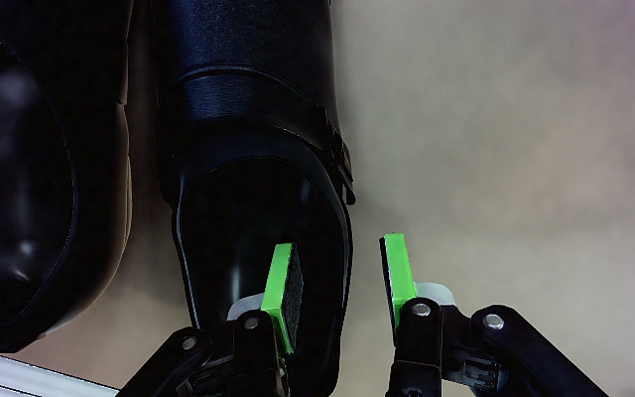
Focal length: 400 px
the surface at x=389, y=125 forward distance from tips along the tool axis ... 104 mm
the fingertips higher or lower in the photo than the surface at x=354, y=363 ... higher
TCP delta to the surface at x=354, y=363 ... 14 mm right / 132 mm down / 53 mm forward
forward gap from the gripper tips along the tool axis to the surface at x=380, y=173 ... 94 mm
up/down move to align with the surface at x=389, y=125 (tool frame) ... 21 mm up
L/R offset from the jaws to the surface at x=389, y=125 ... 30 mm right
